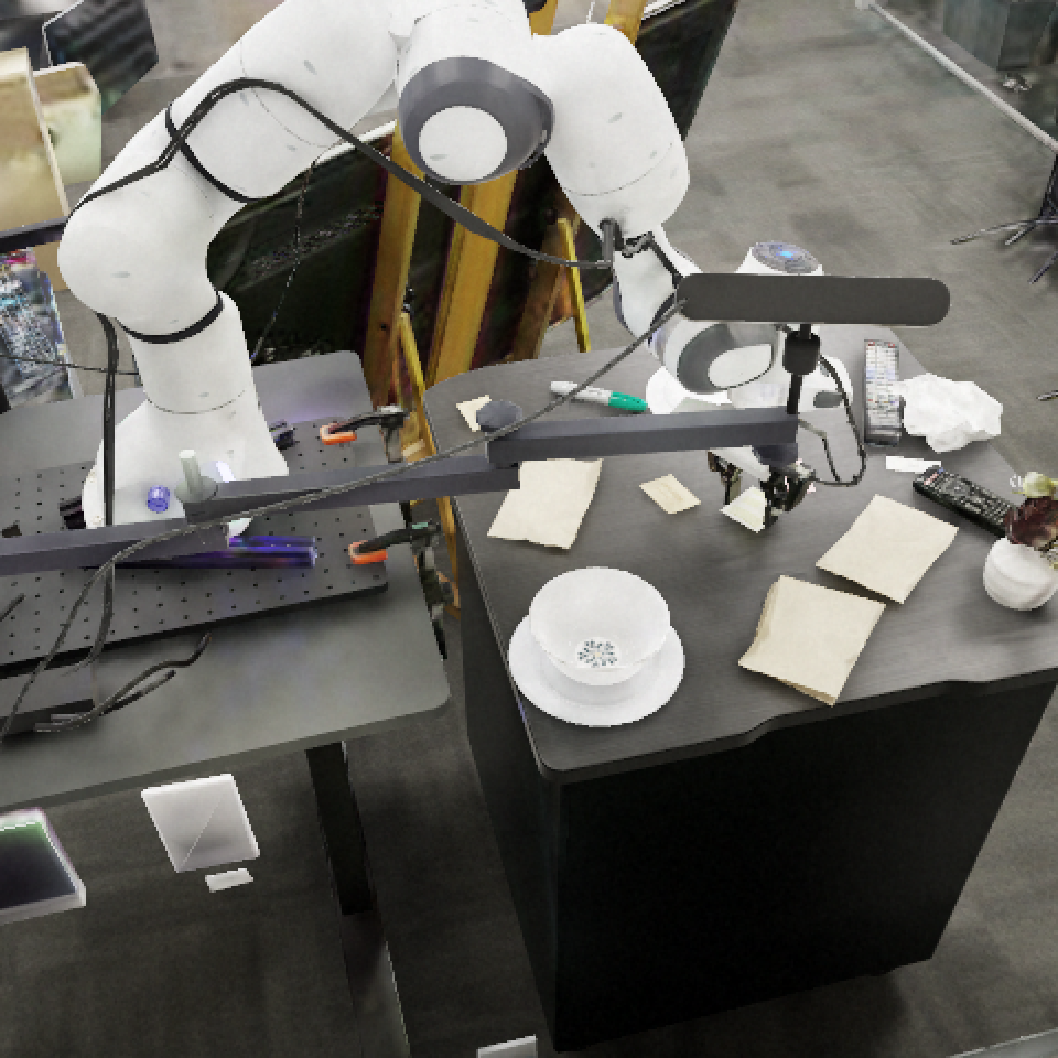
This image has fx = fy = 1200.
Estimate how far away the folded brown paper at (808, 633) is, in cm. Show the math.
Physical size ~ 11.2 cm
Endpoints: (762, 613), (859, 655)
Apparent size = sqrt((859 - 762)**2 + (655 - 613)**2) = 106 px
Distance = focal length * physical size / apparent size = 1200 * 11.2 / 106 = 126.8 cm
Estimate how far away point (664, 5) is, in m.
2.221
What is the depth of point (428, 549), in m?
1.320
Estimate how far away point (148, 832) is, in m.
2.172
